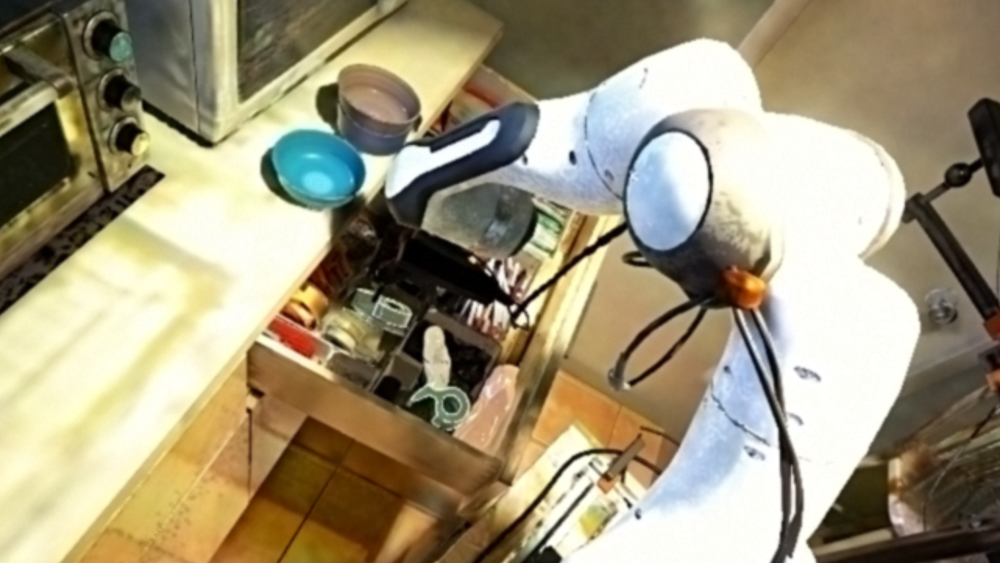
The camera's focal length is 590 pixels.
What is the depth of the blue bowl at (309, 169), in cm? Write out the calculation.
Real span ≈ 12.0 cm
Edges: (285, 134), (350, 199)
Span in the image = √((350 − 285)² + (199 − 134)²) = 92 px
Distance = focal length × real span / span in the image = 590 × 12.0 / 92 = 77.0 cm
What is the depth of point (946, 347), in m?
1.42
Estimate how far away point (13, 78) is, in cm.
47.3
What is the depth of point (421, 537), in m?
1.59
